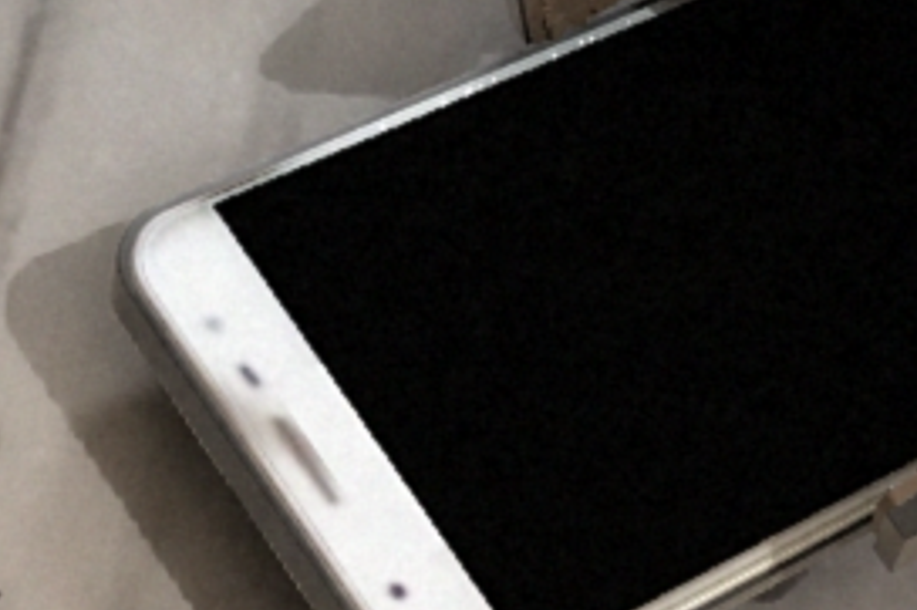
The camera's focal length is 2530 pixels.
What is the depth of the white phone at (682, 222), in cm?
34.1
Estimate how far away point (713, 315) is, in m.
0.328
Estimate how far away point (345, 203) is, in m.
0.322
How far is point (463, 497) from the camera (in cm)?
31.1
